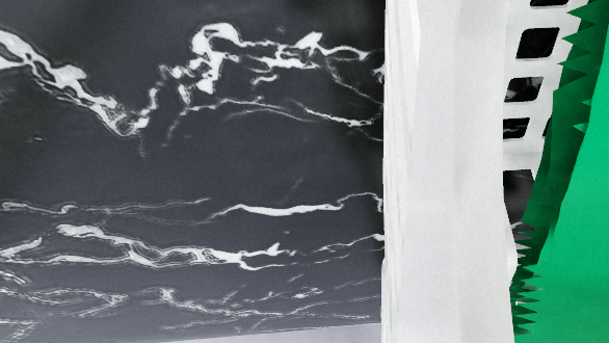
Operator: How far does the point at (x=244, y=180) lie from the point of view of this shot?
(1) 13.0 centimeters
(2) 21.9 centimeters
(3) 36.7 centimeters
Robot: (2) 21.9 centimeters
Operator: How far does the point at (x=550, y=161) lie from the point of view of this shot?
(1) 8.8 centimeters
(2) 6.0 centimeters
(3) 12.9 centimeters
Robot: (3) 12.9 centimeters
Operator: How far does the point at (x=234, y=278) lie from the point of view of this shot?
(1) 28.7 centimeters
(2) 20.0 centimeters
Robot: (1) 28.7 centimeters
Operator: How far does the point at (x=328, y=242) lie from the point of view of this shot?
(1) 40.8 centimeters
(2) 25.8 centimeters
Robot: (2) 25.8 centimeters
